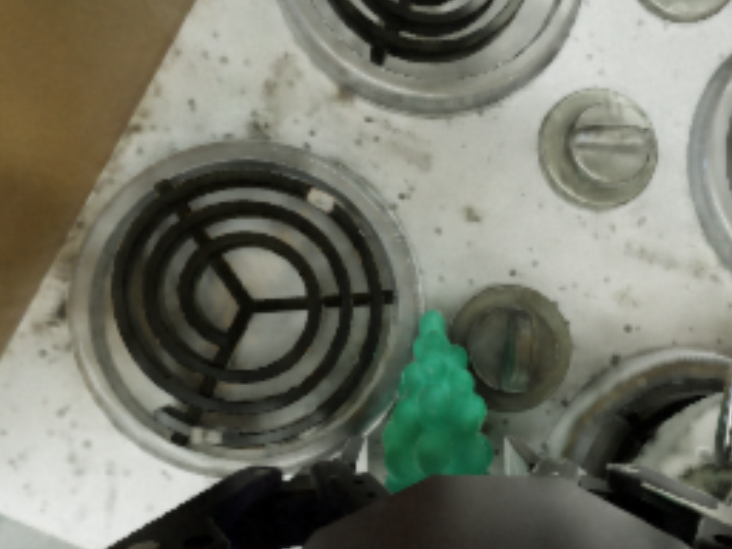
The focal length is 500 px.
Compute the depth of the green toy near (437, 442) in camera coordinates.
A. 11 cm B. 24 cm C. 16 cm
C.
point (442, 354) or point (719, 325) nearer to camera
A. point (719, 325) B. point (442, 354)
B.
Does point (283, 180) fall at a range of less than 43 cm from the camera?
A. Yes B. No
A.
